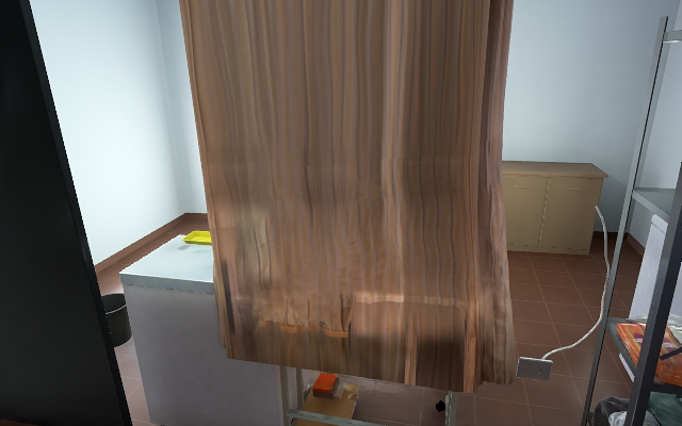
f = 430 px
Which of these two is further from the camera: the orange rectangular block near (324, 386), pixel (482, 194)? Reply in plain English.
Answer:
When the orange rectangular block near (324, 386) and pixel (482, 194) are compared by camera distance, the farther is the orange rectangular block near (324, 386).
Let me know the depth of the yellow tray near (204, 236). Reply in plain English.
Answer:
The distance between the lens and the yellow tray near (204, 236) is 2.28 m.
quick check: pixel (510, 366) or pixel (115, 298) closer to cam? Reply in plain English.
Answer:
Looking at pixel (510, 366) and pixel (115, 298), the camera sits closer to pixel (510, 366).
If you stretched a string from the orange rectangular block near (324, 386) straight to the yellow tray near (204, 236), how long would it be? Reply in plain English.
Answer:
The actual distance between the orange rectangular block near (324, 386) and the yellow tray near (204, 236) is close to 1.00 m.
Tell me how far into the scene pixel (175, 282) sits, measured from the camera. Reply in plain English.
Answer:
Seen from the camera, pixel (175, 282) lies at a depth of 1.83 m.
